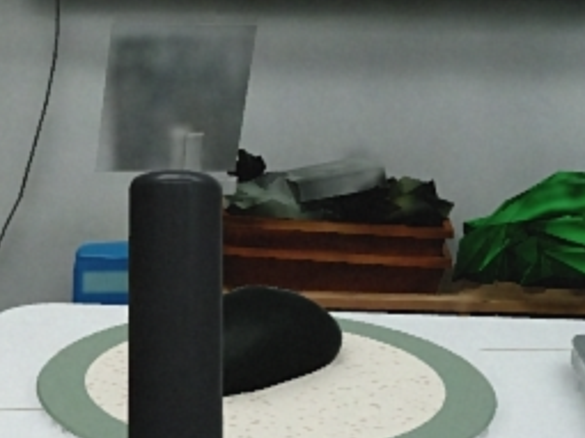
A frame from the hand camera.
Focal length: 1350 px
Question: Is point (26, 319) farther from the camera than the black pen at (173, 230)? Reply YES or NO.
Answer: YES

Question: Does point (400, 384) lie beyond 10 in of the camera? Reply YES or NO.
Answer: YES

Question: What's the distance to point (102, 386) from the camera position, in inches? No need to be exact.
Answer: 25 in

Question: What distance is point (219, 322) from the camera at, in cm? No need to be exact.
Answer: 8 cm

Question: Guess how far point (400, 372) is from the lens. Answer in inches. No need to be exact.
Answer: 26 in

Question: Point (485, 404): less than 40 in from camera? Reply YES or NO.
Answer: YES

